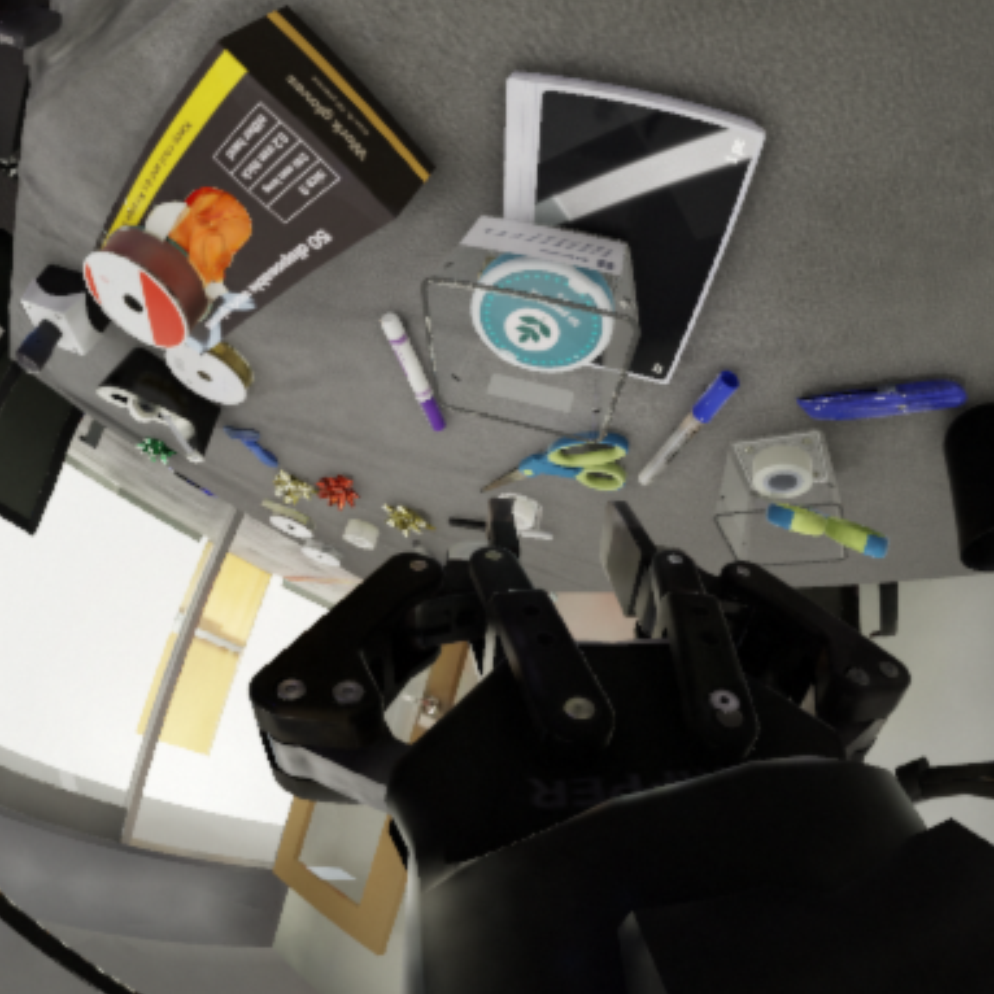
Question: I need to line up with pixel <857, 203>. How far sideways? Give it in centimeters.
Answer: 17.2 centimeters right.

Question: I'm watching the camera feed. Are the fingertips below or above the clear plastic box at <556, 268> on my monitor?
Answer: Below.

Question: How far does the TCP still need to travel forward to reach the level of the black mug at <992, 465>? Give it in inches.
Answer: 2.2 inches.

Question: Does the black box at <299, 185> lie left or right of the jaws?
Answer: Left.

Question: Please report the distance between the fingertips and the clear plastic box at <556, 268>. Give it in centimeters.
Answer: 12.7 centimeters.

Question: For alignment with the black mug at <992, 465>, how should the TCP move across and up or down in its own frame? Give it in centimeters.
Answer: 31.8 centimeters right, 1.3 centimeters up.

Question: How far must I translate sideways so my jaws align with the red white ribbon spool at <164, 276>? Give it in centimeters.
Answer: 22.0 centimeters left.

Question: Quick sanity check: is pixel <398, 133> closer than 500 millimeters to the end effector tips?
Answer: Yes.

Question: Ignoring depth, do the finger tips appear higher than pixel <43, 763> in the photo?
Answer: Yes.

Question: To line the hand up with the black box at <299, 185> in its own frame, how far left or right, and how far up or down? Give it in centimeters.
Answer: 11.5 centimeters left, 13.5 centimeters up.

